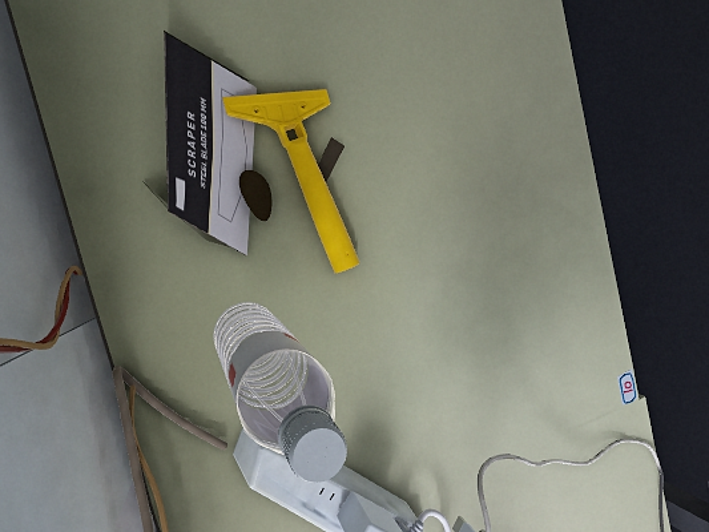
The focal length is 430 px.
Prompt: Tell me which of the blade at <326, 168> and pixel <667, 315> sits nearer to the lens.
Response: the blade at <326, 168>

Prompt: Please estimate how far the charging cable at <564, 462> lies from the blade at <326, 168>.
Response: 42.7cm

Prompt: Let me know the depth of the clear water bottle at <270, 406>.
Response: 24.6cm

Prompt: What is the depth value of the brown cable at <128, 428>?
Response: 35.2cm

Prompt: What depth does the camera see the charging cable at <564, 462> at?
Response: 50.2cm

